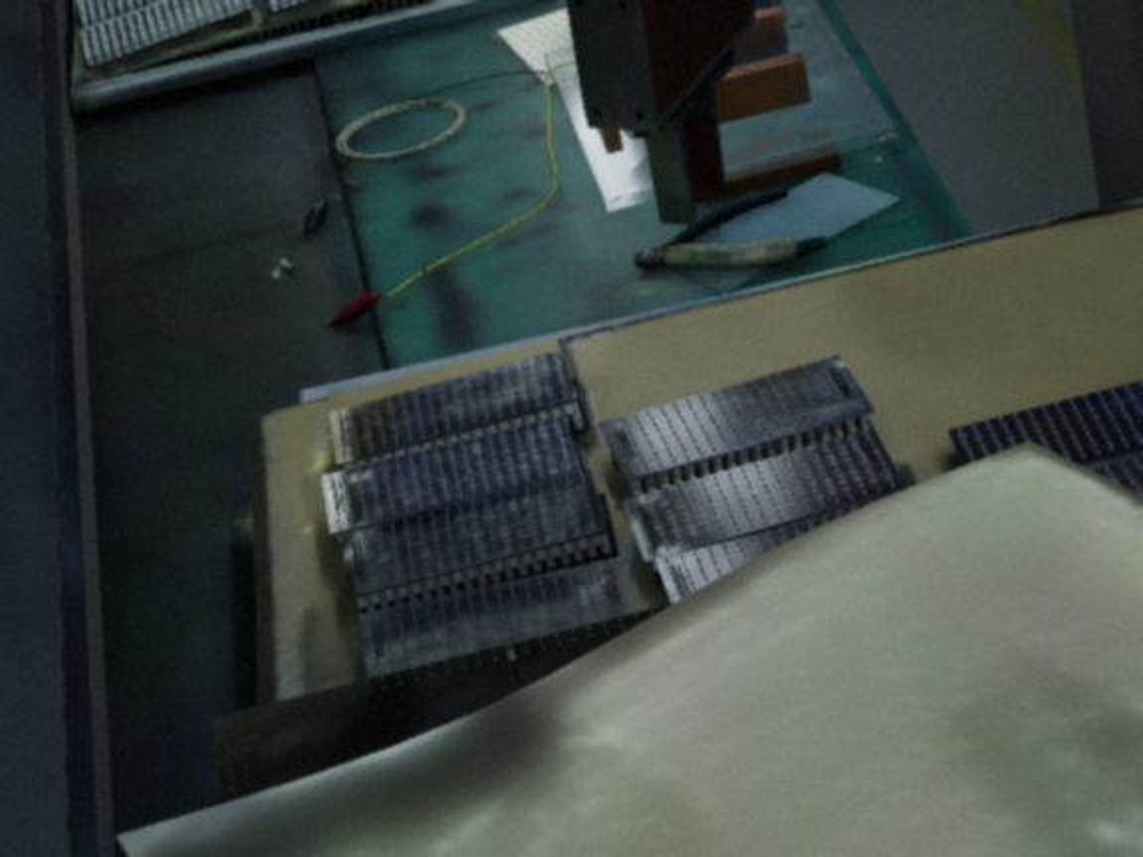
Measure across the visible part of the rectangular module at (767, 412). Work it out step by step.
Physical span ≈ 13.5 cm
Opposite edges: (613, 457), (861, 386)
Span in the image = √((861 − 613)² + (457 − 386)²) = 258 px
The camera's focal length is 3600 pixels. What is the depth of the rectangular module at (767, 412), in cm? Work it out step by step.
Depth = focal length × physical span / span in the image = 3600 × 13.5 / 258 = 188.4 cm
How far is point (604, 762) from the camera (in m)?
1.464
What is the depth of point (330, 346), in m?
2.228
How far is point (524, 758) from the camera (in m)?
1.481
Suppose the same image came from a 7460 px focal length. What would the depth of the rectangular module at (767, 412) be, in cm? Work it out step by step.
Depth = focal length × physical span / span in the image = 7460 × 13.5 / 258 = 390.3 cm
